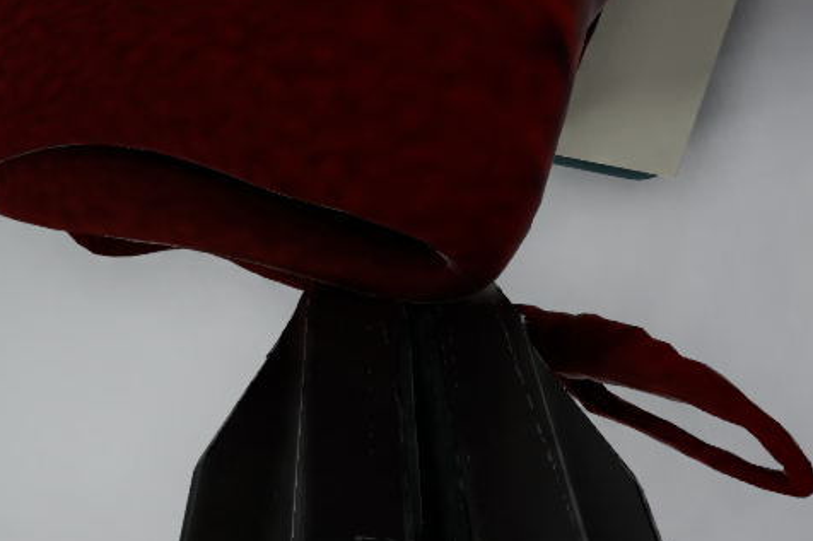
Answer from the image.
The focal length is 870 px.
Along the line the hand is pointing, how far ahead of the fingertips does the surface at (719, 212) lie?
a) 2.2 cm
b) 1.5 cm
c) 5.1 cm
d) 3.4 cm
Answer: d) 3.4 cm
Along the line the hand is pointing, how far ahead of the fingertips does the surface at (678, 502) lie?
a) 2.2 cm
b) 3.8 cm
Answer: a) 2.2 cm
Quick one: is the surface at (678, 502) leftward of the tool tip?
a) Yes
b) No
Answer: b) No
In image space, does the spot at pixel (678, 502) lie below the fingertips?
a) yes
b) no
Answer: a) yes
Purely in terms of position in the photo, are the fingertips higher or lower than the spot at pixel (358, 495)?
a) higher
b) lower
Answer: a) higher
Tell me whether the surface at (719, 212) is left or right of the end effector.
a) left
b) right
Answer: b) right
